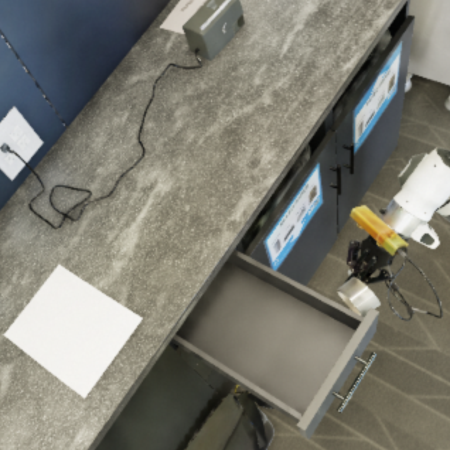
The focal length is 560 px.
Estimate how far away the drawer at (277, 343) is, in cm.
129.7
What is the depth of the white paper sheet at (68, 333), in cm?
131.1
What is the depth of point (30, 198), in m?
1.52
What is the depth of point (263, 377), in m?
1.33
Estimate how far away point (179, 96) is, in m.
1.53
